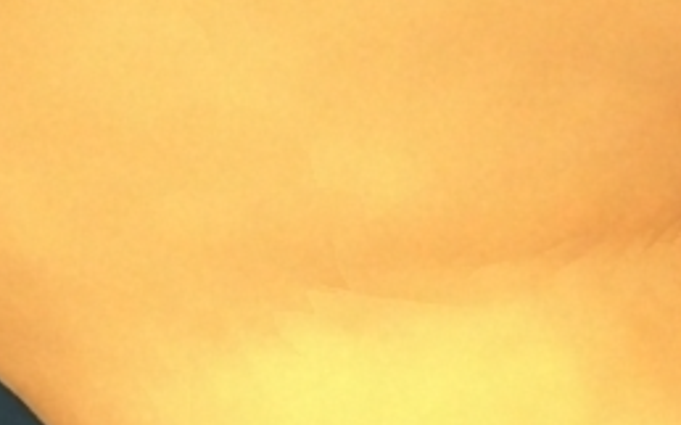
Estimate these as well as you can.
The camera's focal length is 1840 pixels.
[request] is the spot at pixel x=109, y=407 further away than 5 cm from cam
Write 1 for yes and 0 for no.
[reply] 1
[request] In the actual world, the spot at pixel x=516, y=291 is how far from the spot at pixel x=109, y=407? No need to be exact.
[reply] about 3 cm
[request] What's the distance from my viewpoint to the spot at pixel x=88, y=265? No need to be exact.
[reply] about 11 cm
